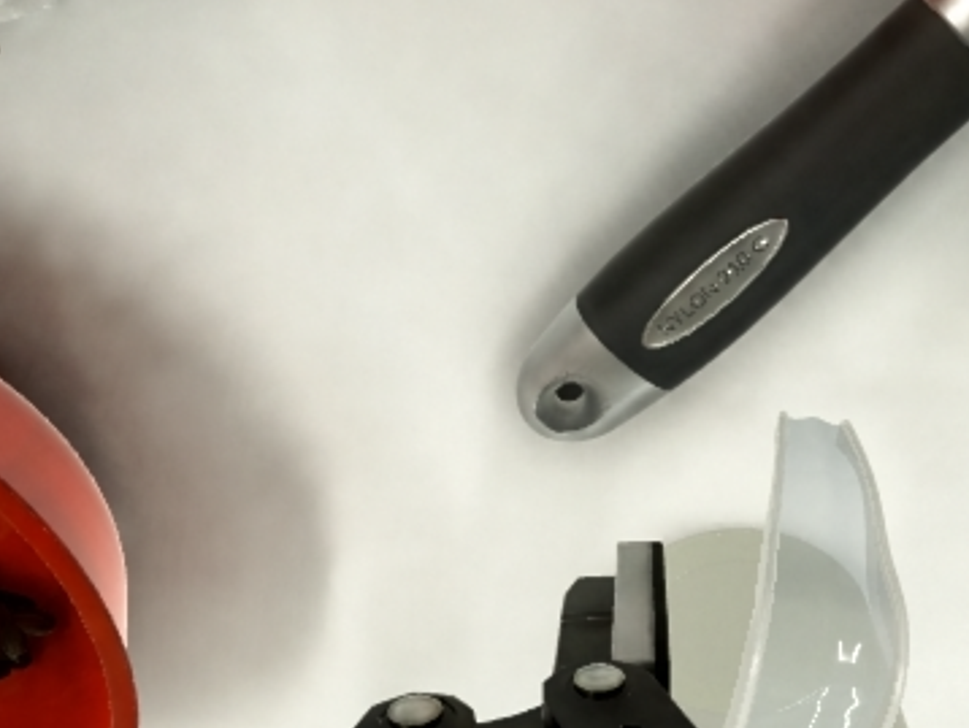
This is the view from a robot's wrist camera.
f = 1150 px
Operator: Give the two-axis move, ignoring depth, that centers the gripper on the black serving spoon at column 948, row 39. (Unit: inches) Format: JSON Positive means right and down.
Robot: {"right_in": 0.8, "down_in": -3.0}
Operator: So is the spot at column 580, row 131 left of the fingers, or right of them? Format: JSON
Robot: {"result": "left"}
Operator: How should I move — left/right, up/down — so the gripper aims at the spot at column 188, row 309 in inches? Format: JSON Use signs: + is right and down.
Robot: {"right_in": -5.1, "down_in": -0.8}
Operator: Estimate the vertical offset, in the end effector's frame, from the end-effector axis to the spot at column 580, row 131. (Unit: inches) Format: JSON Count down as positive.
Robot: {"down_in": -2.3}
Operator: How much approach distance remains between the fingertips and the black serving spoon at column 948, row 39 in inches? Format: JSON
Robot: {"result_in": 1.9}
